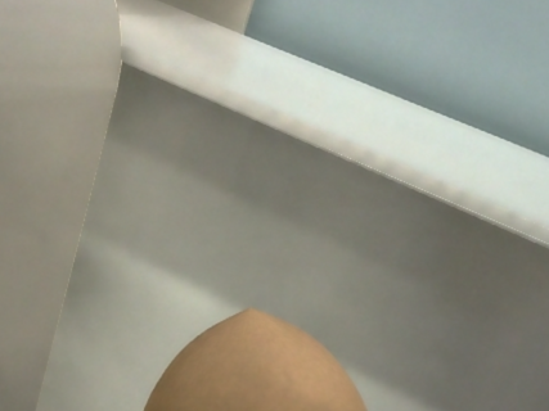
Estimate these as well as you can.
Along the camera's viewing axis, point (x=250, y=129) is 20.7 centimetres out.
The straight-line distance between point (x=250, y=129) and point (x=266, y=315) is 10.4 centimetres.
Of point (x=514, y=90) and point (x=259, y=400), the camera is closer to point (x=259, y=400).
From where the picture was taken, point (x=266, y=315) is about 10.9 centimetres away.
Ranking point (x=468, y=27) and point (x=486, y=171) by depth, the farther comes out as point (x=468, y=27).
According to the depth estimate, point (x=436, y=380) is 19.8 centimetres from the camera.
